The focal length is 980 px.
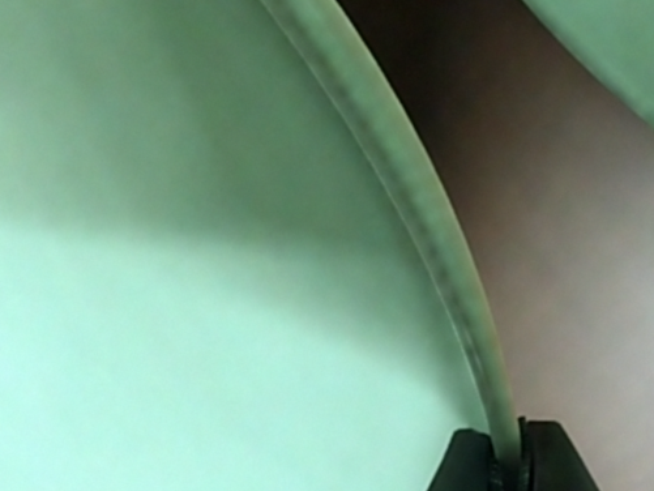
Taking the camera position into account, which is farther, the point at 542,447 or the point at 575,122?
the point at 575,122

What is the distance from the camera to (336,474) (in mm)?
119

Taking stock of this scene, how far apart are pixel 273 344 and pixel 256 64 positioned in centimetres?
3.4

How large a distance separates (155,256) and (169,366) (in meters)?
0.016

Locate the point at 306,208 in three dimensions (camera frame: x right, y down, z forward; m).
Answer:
(-0.002, -0.004, 0.099)

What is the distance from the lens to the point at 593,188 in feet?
0.468

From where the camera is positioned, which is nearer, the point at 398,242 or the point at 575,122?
the point at 398,242

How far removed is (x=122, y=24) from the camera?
0.314 feet

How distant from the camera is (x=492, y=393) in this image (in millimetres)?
77

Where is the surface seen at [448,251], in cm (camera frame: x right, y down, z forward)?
(0.9, 0.0, 7.3)

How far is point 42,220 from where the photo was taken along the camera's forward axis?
0.115 meters

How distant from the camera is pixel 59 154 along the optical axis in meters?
0.108

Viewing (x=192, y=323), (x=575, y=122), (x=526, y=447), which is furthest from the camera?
(x=575, y=122)

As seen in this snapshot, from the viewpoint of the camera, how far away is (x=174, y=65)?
0.315 ft

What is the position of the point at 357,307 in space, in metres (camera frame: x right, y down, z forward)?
(0.003, 0.007, 0.103)

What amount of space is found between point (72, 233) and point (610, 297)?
82 mm

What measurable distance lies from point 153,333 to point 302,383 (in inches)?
0.75

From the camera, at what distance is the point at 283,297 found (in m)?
0.106

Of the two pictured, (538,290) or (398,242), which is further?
(538,290)

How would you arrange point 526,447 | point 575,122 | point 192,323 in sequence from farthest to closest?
point 575,122 > point 192,323 > point 526,447

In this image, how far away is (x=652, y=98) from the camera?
0.101 metres

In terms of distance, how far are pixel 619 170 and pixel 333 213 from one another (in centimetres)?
6.0

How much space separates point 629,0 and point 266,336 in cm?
5.5
